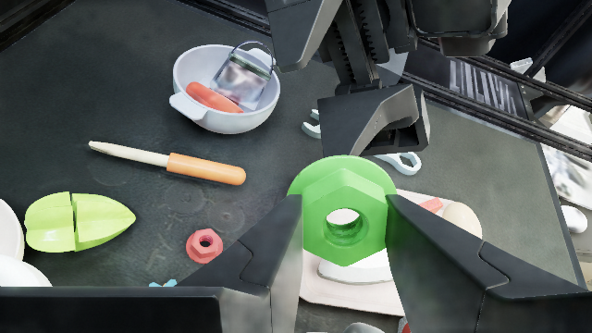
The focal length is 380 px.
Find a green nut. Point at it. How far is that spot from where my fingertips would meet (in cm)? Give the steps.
Where the fingertips would meet: at (337, 211), depth ≈ 11.0 cm
Green nut: at (354, 186), depth ≈ 10.1 cm
Forward = object depth − fingertip depth = 10.1 − 11.0 = -0.9 cm
Right of the fingertips ≈ 0.4 cm
Down from the fingertips ≈ -0.8 cm
Total distance = √(forward² + right² + down²) = √((-0.9)² + 0.4² + (-0.8)²) = 1.3 cm
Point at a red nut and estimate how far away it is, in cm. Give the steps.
Location: (192, 242)
Edge pixels: (189, 256), (218, 235)
Size in pixels = √((218 − 189)² + (256 − 235)²) = 36 px
True size ≈ 3.1 cm
Distance = focal length × true size / size in pixels = 380 × 3.1 / 36 = 32.7 cm
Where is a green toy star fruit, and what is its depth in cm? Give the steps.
Location: (101, 211)
Edge pixels: (103, 196), (105, 242)
Size in pixels = √((105 − 103)² + (242 − 196)²) = 46 px
True size ≈ 3.9 cm
Distance = focal length × true size / size in pixels = 380 × 3.9 / 46 = 32.2 cm
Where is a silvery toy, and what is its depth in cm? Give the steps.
Location: (248, 85)
Edge pixels: (225, 60), (267, 81)
Size in pixels = √((267 − 225)² + (81 − 60)²) = 47 px
True size ≈ 5.3 cm
Distance = focal length × true size / size in pixels = 380 × 5.3 / 47 = 42.9 cm
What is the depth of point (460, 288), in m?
0.065
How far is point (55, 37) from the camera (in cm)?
46.8
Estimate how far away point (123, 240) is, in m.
0.337
